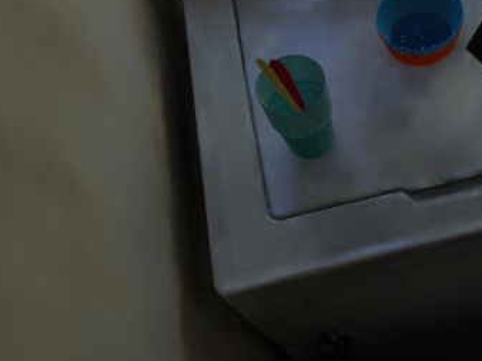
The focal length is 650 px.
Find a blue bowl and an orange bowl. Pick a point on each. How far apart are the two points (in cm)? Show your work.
Blue bowl: at (421, 7), depth ≈ 95.1 cm
Orange bowl: at (425, 62), depth ≈ 89.9 cm
Offset across the image ≈ 8.5 cm
Depth offset = 95.1 − 89.9 = 5.2 cm
Distance = √(offset across the image² + depth offset²) = √(8.5² + 5.2²) = 10.0 cm
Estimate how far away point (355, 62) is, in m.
0.950
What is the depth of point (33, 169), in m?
0.589
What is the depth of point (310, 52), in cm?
97.8
